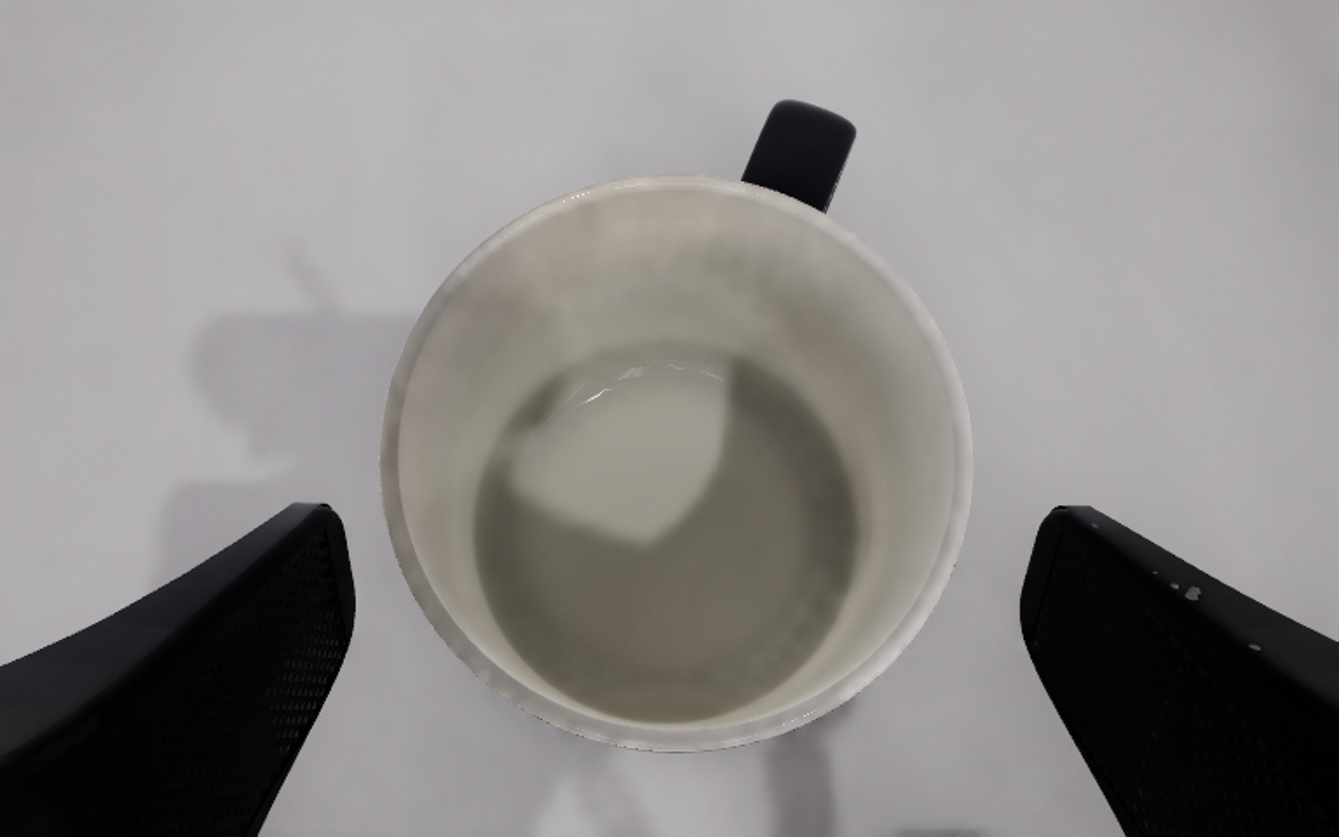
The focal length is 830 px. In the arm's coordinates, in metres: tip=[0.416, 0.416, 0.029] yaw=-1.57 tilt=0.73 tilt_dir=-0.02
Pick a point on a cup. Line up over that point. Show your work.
Cup: pixel (591, 452)
Spot straight below the gripper: (674, 591)
Gap right in the picture ≈ -0.020 m
Gap up in the picture ≈ 0.033 m
Picture right, in the arm's axes = (cos(yaw), sin(yaw)) = (cos(-1.57), sin(-1.57)) = (0.001, -1.000)
Picture up, in the arm's axes = (-sin(yaw), cos(yaw)) = (1.000, 0.001)
Move = gap right * picture right + gap up * picture up = -0.020 * (0.001, -1.000) + 0.033 * (1.000, 0.001) = (0.033, 0.020) m
Target = tip + move = (0.416, 0.416) + (0.033, 0.020) = (0.449, 0.436) m
Distance to move = sqrt(0.033^2 + 0.020^2) = 0.039 m
Lined up before moving (within 0.02 m)? 0.039 >= 0.02, so no
